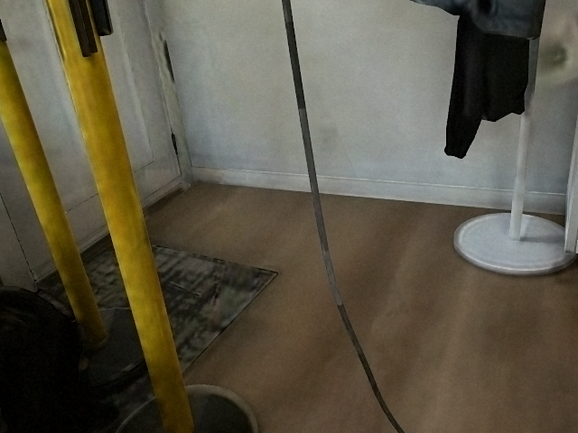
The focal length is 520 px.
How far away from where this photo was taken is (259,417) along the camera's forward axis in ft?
4.07

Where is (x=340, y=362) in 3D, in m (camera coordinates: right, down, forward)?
(0.139, 0.390, 1.377)

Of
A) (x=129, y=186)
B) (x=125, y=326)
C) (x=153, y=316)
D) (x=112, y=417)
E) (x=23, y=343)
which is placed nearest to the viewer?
(x=129, y=186)

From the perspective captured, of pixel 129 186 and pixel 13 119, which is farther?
pixel 13 119

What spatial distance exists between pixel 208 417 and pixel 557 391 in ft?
2.70

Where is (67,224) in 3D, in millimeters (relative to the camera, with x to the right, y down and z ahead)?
(-578, 20, 1343)

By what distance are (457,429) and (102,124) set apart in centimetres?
97.4

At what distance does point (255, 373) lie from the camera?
4.505 feet

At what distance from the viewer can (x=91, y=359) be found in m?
1.43

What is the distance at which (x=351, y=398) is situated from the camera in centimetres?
126.2

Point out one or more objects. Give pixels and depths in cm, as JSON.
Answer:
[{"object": "yellow post", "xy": [168, 409], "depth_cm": 110.1}]

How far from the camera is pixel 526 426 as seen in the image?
1137 mm

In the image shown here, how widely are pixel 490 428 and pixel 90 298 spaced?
107.3cm

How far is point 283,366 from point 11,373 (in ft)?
2.23

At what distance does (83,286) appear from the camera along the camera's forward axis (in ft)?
4.63

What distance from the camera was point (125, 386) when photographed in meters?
1.38

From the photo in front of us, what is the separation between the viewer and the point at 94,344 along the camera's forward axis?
148.0cm

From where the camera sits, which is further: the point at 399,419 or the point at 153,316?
the point at 399,419
